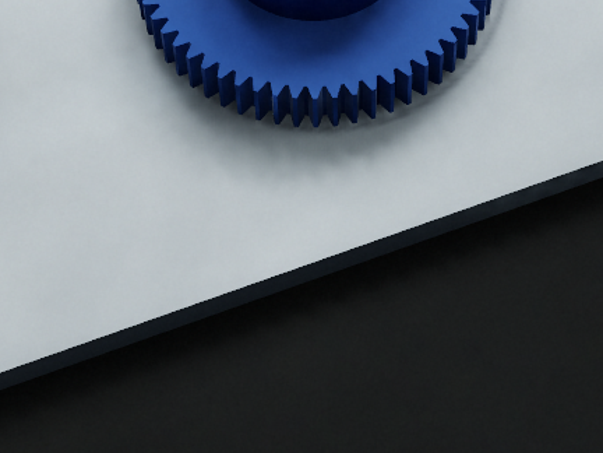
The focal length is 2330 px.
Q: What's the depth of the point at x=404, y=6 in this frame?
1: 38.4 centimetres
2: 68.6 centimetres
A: 1: 38.4 centimetres
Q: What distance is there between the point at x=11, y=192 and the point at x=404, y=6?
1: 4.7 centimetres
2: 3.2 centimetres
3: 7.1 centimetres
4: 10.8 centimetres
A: 3: 7.1 centimetres
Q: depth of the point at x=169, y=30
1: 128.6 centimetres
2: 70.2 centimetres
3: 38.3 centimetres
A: 3: 38.3 centimetres
